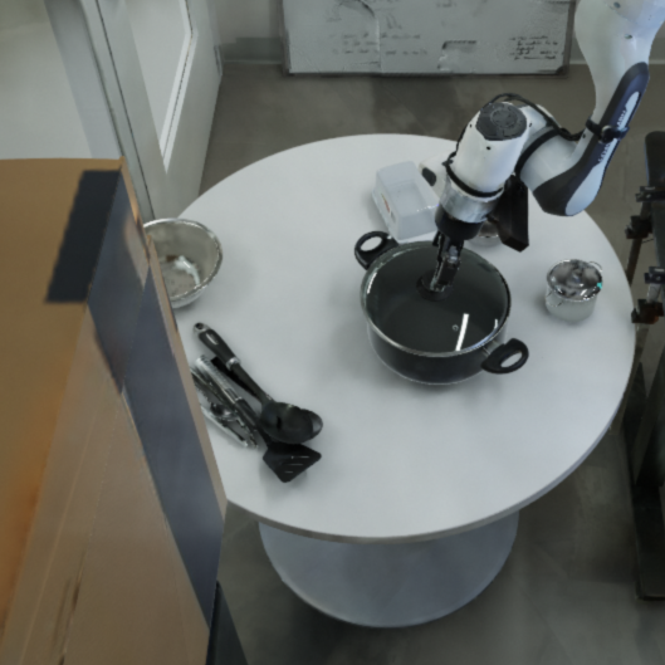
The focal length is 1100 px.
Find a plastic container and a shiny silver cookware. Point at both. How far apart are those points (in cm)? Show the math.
Plastic container: at (409, 216), depth ≈ 202.2 cm
Shiny silver cookware: at (570, 277), depth ≈ 191.9 cm
Offset in the image plane ≈ 30.2 cm
Depth offset = 202.2 - 191.9 = 10.3 cm
Distance = sqrt(offset in the image plane^2 + depth offset^2) = sqrt(30.2^2 + 10.3^2) = 31.9 cm
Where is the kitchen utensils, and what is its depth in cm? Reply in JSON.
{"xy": [277, 451], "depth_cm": 176.1}
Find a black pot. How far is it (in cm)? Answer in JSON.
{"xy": [460, 366], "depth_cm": 180.2}
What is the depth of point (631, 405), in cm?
262.0
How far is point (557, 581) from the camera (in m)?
2.397
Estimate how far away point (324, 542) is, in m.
2.441
